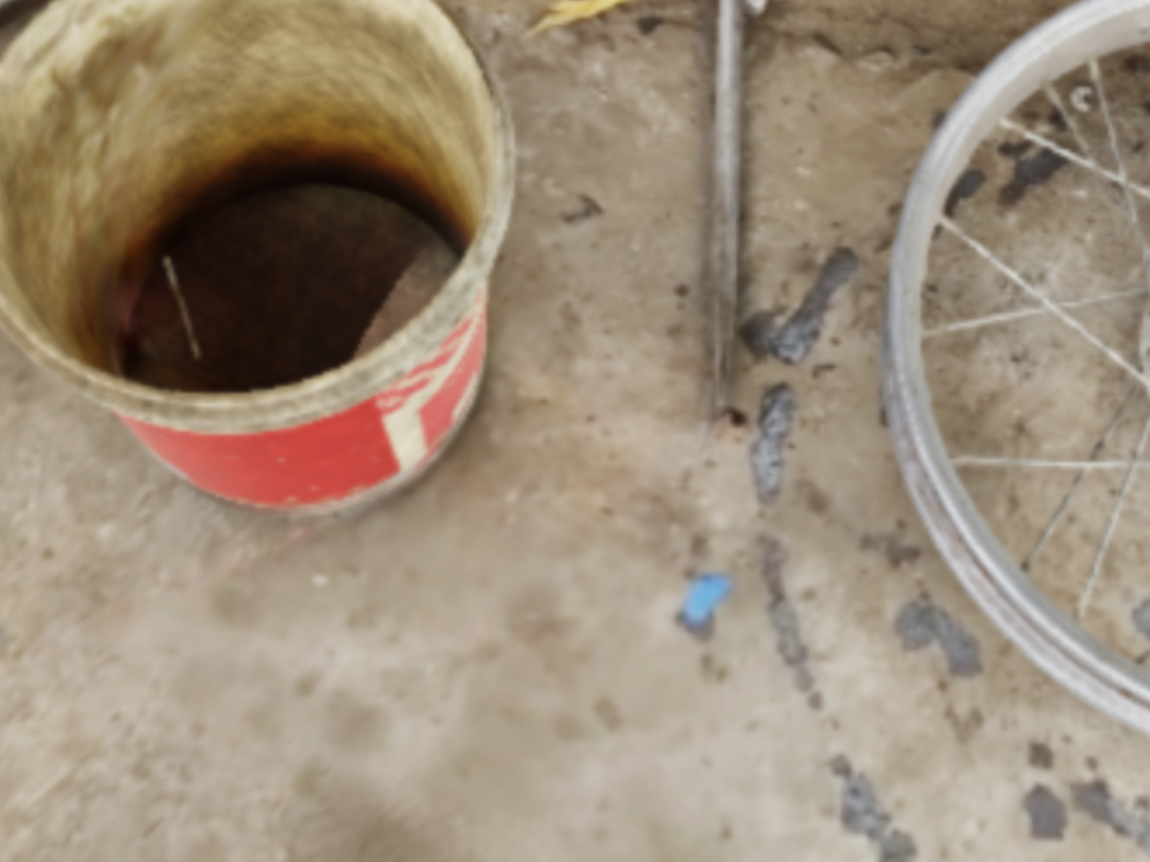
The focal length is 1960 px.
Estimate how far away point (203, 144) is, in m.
0.97
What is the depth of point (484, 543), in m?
0.97
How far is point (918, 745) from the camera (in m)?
0.95
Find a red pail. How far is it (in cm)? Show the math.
Position in the image: (224, 92)
Edge pixels: (34, 17), (478, 378)
Apparent size = sqrt((478 - 34)**2 + (378 - 17)**2) = 572 px
Actual size ~ 25.3 cm
Depth = focal length * actual size / apparent size = 1960 * 25.3 / 572 = 86.7 cm
